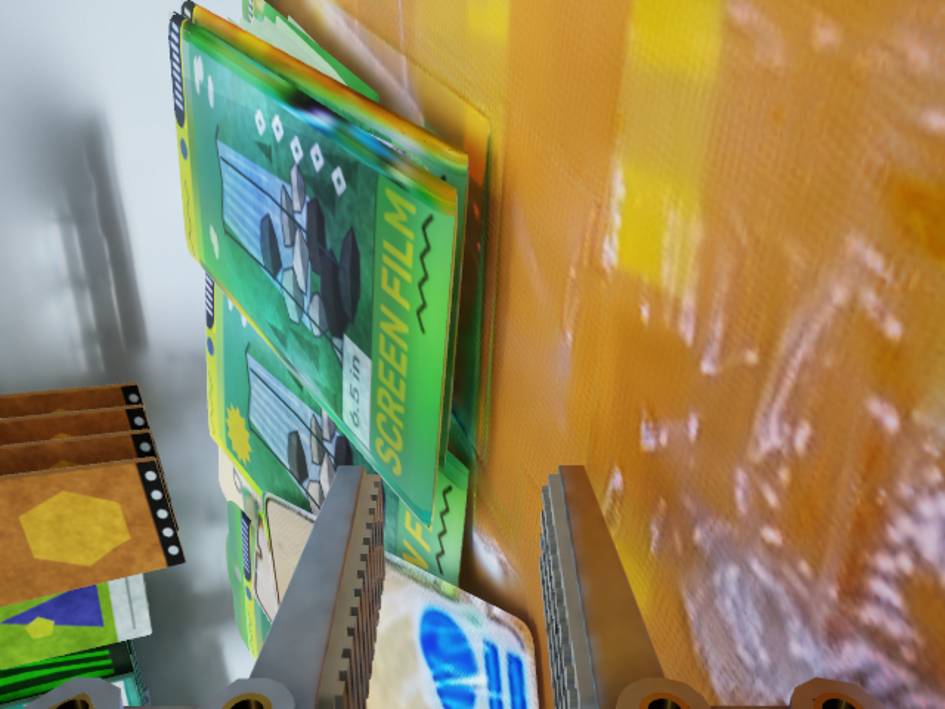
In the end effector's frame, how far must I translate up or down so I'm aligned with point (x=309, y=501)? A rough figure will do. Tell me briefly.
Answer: Shift 10 centimeters down.
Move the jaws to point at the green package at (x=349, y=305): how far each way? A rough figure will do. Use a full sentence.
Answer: To aim the arm at the green package at (x=349, y=305), jog it 3 centimeters left and 1 centimeter up.
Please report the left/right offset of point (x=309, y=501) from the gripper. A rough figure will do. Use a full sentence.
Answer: I need to move sideways to line up with point (x=309, y=501), and the move is 6 centimeters left.
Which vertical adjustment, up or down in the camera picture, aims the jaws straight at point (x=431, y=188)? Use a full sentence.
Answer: From the wrist cam's viewpoint, getting the tool on point (x=431, y=188) means going up.
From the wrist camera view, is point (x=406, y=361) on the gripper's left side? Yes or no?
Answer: yes
